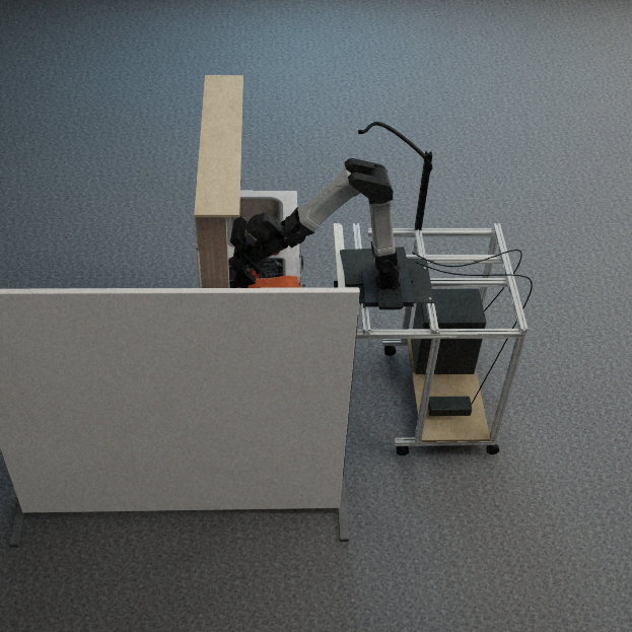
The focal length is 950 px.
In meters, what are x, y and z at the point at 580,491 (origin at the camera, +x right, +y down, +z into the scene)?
(0.852, 0.565, 3.053)

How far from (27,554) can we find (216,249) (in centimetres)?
115.2

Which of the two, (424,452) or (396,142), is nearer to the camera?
(424,452)

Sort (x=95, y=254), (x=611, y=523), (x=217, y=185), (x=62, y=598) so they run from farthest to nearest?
(x=95, y=254)
(x=611, y=523)
(x=62, y=598)
(x=217, y=185)

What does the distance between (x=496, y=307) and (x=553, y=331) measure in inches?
9.03

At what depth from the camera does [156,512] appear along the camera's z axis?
2.946m

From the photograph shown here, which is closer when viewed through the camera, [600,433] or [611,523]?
[611,523]

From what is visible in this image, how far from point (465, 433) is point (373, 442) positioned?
0.304 m

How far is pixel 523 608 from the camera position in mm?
2764

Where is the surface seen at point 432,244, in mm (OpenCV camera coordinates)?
(475, -289, 3861)

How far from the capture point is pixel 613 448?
3.175 meters

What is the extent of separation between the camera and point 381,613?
2.738 metres

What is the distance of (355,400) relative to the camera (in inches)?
129.30

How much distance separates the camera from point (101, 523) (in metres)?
2.912

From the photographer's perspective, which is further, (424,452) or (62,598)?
(424,452)

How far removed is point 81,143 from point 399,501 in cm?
227.2

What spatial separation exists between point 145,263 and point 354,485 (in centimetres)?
129.1

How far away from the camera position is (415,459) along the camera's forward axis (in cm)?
312.0

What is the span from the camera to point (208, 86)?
269.9 centimetres

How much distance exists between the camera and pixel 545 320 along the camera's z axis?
11.762 ft

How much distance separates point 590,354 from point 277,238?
4.853 ft

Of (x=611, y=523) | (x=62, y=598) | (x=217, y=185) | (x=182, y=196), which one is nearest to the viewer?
(x=217, y=185)

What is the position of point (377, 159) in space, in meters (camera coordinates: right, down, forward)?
(0.277, -0.699, 4.249)
